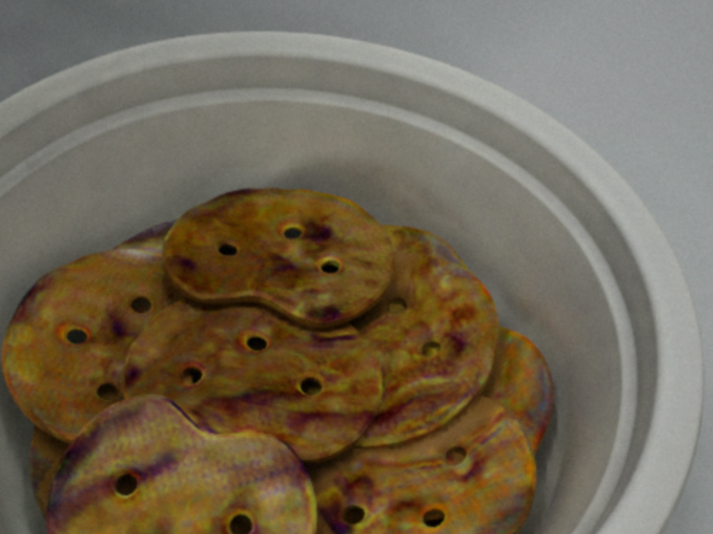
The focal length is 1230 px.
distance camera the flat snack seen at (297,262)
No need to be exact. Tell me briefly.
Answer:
10 inches or so.
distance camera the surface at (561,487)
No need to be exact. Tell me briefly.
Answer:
9 inches or so.
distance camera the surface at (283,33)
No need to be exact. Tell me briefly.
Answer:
11 inches or so.
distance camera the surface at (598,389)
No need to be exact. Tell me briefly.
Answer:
9 inches or so.
